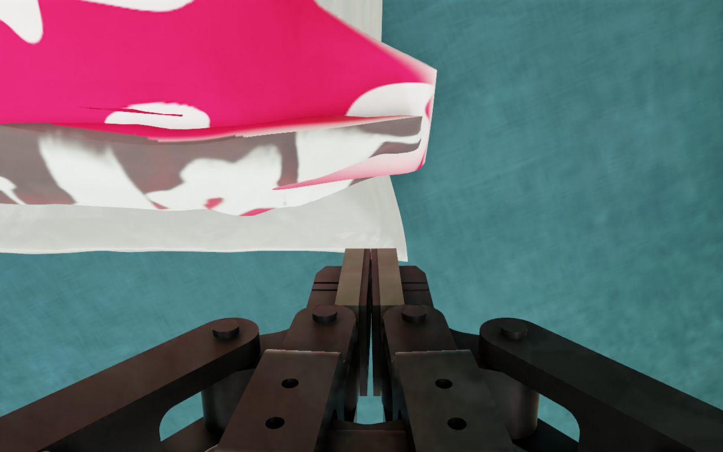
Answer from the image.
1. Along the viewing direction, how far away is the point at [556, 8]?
25.8 cm
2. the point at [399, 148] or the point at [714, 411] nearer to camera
the point at [714, 411]
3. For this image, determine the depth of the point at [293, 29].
16.7 cm
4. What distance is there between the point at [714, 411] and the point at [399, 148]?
12.2 cm
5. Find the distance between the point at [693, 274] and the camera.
29.7 cm
